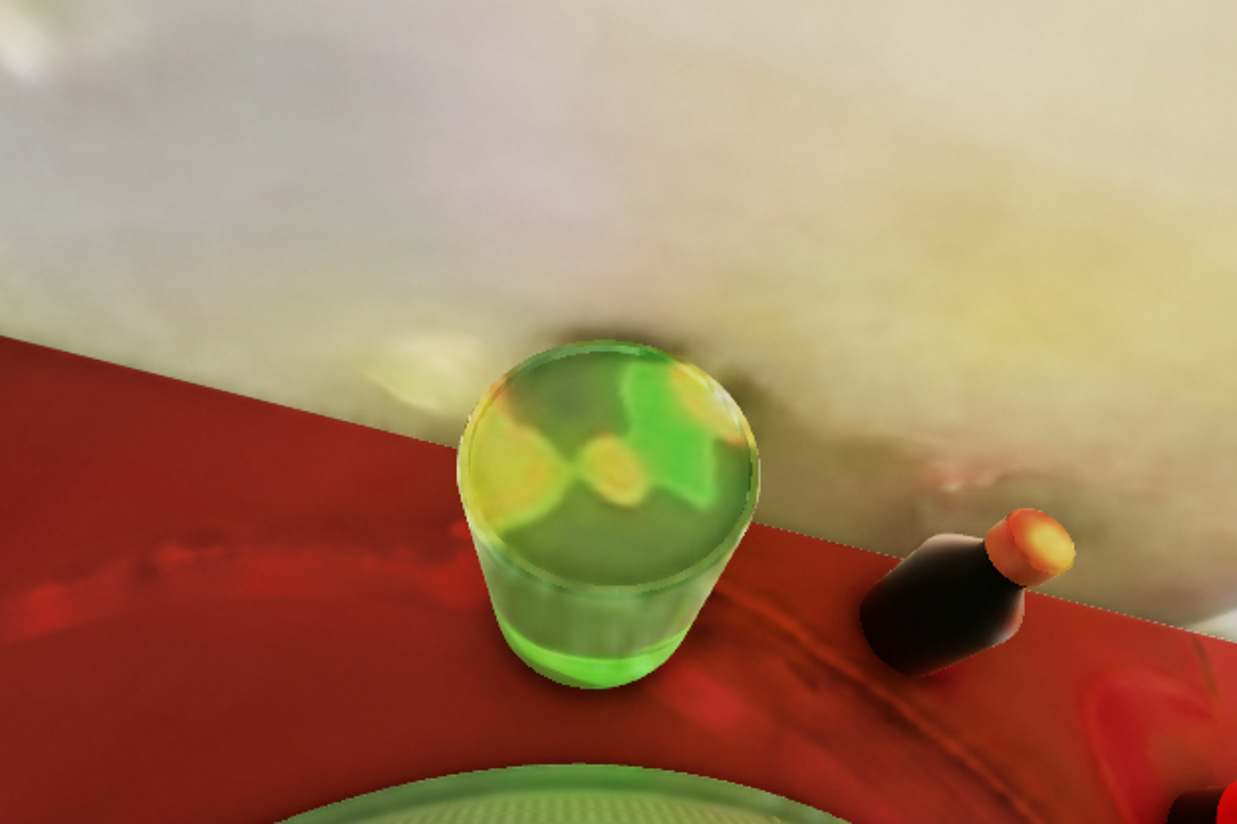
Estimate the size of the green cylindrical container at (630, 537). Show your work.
True span ≈ 11.1 cm
Edges: (570, 343), (664, 660)
Span in the image = √((664 − 570)² + (660 − 343)²) = 331 px
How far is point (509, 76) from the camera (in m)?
0.133
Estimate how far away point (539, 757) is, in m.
0.201
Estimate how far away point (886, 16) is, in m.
0.111
